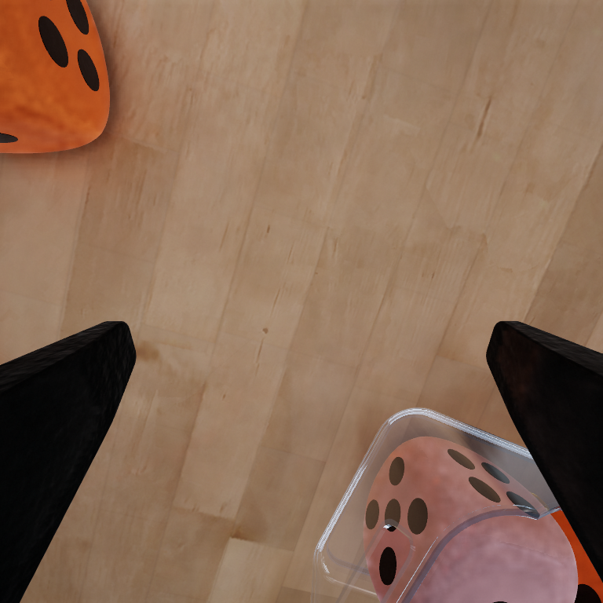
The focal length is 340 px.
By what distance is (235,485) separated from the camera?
23.8cm

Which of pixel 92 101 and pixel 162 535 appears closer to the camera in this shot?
pixel 92 101

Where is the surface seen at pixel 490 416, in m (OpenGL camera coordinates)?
(0.131, -0.080, -0.235)

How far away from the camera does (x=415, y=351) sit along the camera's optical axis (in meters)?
0.223

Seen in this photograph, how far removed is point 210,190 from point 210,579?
0.278 m

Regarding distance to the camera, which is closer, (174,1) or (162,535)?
(174,1)

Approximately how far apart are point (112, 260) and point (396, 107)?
18.8cm

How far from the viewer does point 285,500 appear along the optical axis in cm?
24.2

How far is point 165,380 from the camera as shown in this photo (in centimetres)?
22.0

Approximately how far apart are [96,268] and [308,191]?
0.135m

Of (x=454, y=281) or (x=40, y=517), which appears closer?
(x=40, y=517)

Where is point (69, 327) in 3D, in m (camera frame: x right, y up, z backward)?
(-0.144, -0.016, -0.211)

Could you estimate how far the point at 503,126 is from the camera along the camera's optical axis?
0.648ft

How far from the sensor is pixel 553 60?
7.54 inches

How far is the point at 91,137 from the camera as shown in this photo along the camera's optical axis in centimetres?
17.0

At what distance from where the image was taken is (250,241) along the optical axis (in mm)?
205

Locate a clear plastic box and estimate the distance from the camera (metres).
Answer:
(399, 482), 0.168 metres

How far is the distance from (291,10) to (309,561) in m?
0.358
